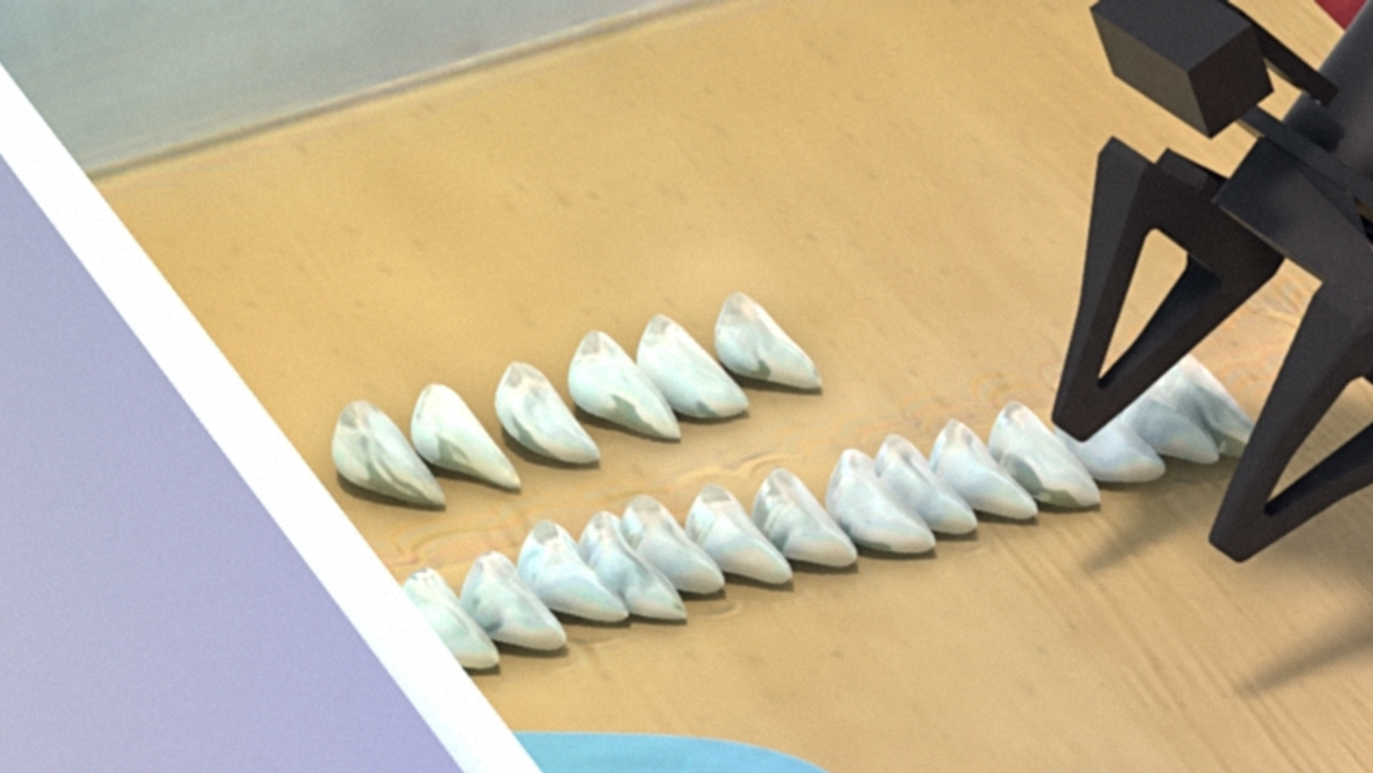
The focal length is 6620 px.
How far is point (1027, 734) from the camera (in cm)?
179.4
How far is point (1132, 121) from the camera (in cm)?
203.4
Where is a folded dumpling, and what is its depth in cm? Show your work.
Position in the image: (530, 398)
Edge pixels: (504, 374), (568, 461)
Span in the image = sqrt((568 - 504)^2 + (461 - 374)^2) = 108 px
Physical span ≈ 3.1 cm
Distance from the camera = focal length * physical span / span in the image = 6620 * 3.1 / 108 = 190.0 cm
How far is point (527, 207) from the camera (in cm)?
201.3
